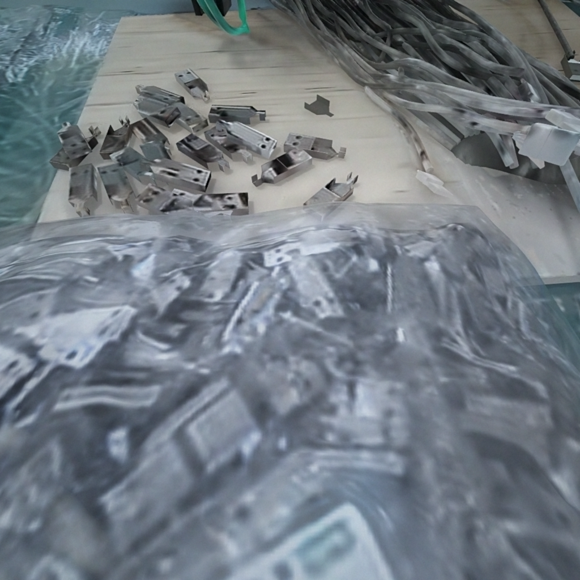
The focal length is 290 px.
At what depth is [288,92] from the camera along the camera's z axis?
20.4cm

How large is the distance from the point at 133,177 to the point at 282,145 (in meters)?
0.088

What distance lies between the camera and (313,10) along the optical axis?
0.801 feet

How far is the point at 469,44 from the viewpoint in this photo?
0.182 m

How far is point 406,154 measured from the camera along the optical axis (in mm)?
172

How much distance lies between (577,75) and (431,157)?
0.136 m

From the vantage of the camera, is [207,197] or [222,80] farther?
[222,80]

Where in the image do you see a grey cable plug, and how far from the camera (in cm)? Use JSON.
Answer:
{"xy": [567, 64], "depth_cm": 20.8}

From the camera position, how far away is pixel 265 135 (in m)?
0.171

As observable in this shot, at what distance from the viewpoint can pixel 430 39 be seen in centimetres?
18.7

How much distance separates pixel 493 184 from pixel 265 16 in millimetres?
249

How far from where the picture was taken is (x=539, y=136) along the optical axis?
11.9cm

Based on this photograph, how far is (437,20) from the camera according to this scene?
0.204 metres

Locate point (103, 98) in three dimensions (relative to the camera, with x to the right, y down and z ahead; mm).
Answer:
(-129, -132, 204)

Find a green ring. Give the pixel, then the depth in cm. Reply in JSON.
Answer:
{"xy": [217, 16], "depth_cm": 19.8}

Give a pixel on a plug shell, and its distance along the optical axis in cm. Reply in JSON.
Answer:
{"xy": [118, 179], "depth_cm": 15.7}

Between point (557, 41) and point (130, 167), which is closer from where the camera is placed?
point (130, 167)

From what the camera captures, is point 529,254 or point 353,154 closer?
point 529,254

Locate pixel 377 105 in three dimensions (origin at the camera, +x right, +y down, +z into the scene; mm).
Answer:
(58, -123, 196)

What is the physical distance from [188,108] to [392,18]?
16.8 centimetres
